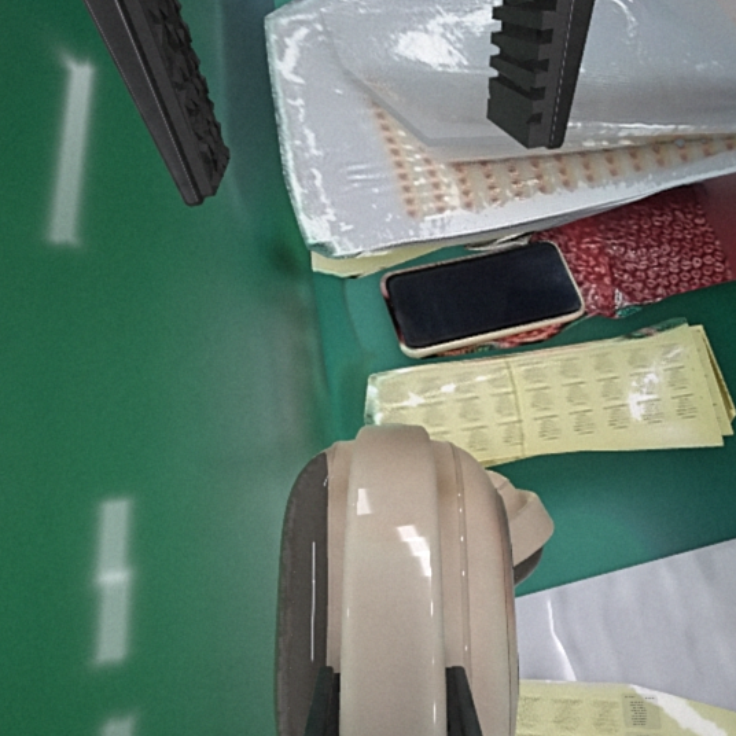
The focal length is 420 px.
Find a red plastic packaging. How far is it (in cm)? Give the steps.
Pixel: (614, 278)
Opposite edges: (594, 214), (625, 317)
Apparent span = √((625 - 594)² + (317 - 214)²) = 108 px
Real span ≈ 10.6 cm
Depth = focal length × real span / apparent span = 420 × 10.6 / 108 = 41.2 cm
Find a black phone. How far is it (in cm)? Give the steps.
Pixel: (499, 286)
Opposite edges: (389, 318), (571, 274)
Apparent span = √((571 - 389)² + (318 - 274)²) = 187 px
Real span ≈ 16.7 cm
Depth = focal length × real span / apparent span = 420 × 16.7 / 187 = 37.5 cm
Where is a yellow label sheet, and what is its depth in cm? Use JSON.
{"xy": [562, 735], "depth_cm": 30.0}
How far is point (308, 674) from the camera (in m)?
0.116
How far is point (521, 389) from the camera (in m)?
0.336
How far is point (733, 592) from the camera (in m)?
0.328
